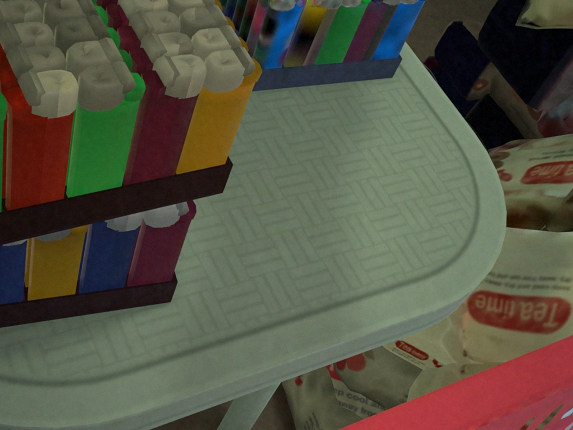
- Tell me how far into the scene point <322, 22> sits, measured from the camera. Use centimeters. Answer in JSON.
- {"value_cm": 51.1}
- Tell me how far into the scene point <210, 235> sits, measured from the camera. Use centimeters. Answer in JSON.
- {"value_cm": 45.2}
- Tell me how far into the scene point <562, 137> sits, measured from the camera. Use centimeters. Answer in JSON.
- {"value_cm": 84.1}
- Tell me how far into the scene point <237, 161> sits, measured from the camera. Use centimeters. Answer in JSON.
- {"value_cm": 49.4}
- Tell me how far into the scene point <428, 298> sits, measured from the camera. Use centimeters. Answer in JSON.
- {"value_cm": 47.1}
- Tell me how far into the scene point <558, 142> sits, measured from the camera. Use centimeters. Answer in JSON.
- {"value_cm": 83.3}
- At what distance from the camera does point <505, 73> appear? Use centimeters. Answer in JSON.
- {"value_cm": 92.9}
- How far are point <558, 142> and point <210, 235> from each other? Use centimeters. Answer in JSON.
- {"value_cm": 51.6}
